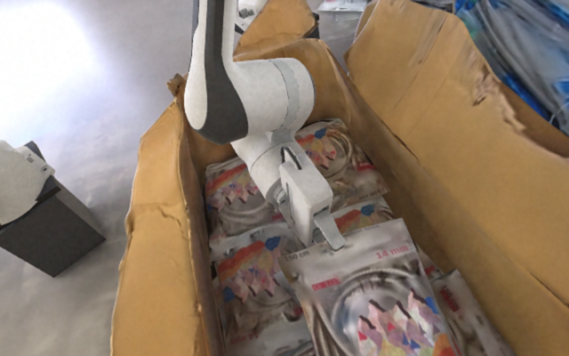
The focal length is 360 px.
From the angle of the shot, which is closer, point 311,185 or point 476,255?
point 311,185

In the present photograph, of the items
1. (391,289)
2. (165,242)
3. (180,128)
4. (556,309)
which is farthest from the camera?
(180,128)

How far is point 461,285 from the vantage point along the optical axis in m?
0.56

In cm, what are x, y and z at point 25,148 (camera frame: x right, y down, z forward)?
(-60.6, -7.0, 84.5)

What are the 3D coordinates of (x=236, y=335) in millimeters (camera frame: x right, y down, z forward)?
(-78, 255, 585)

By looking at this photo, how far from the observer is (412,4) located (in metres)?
0.54

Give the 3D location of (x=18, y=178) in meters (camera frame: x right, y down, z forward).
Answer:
(-0.523, 0.001, 0.711)

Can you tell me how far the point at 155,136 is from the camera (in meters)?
0.65

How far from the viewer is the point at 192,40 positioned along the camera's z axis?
0.43m

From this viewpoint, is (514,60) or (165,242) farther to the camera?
(514,60)

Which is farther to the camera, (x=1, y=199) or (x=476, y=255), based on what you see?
(x=1, y=199)

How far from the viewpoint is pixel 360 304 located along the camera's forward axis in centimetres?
45.5

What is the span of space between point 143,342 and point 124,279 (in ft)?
0.34

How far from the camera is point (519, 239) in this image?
0.40 metres

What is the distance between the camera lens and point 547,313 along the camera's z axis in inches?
15.93

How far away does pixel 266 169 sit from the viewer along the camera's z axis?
1.665ft

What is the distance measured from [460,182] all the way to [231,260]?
0.41 meters

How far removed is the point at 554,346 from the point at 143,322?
47.8 centimetres

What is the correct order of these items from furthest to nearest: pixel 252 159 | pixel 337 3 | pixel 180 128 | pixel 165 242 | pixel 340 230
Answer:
pixel 337 3 > pixel 340 230 > pixel 180 128 > pixel 252 159 > pixel 165 242

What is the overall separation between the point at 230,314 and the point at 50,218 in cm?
46.1

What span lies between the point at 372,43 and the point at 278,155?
0.926ft

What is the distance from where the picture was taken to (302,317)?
0.58 m

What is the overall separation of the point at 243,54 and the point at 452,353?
61.1 centimetres
